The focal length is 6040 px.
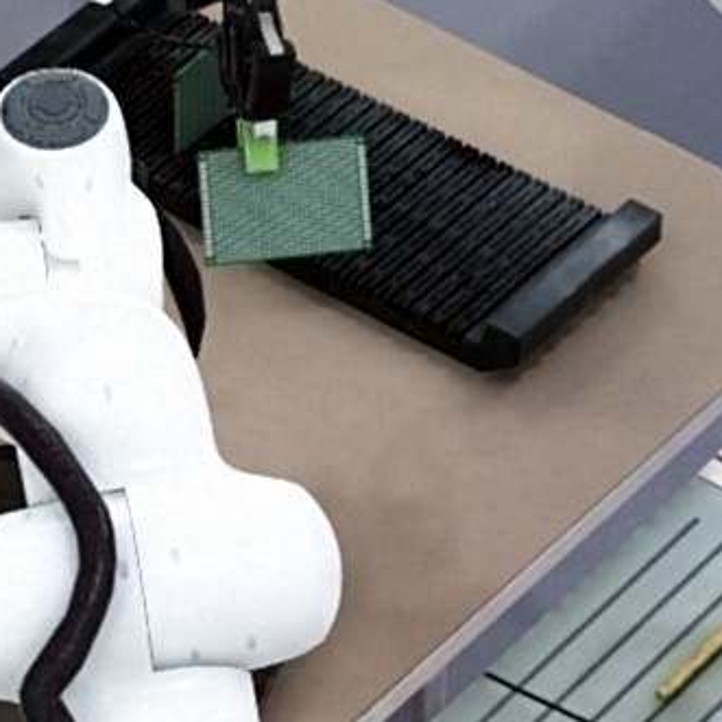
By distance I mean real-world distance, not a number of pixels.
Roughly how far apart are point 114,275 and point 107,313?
0.251 metres

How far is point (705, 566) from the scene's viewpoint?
14.272ft

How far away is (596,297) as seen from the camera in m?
4.366

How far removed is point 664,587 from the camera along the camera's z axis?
433.2 centimetres

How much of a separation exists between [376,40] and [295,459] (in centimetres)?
47.8

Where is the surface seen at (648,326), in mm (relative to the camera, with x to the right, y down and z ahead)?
(207, -25, 4344)

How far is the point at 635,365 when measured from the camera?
14.144ft

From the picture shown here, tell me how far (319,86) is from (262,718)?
64.6 centimetres

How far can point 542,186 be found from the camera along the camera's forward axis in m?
4.418

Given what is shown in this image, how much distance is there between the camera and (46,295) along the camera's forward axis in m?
3.492

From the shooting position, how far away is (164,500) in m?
3.329

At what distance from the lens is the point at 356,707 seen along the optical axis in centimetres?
404.2

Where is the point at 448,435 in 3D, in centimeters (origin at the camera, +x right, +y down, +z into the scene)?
(6.1, 5.2, 425.0)

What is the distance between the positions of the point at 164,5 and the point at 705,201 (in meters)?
0.443

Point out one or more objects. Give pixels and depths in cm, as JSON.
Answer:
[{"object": "green pcb", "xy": [328, 188], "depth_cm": 418.7}]
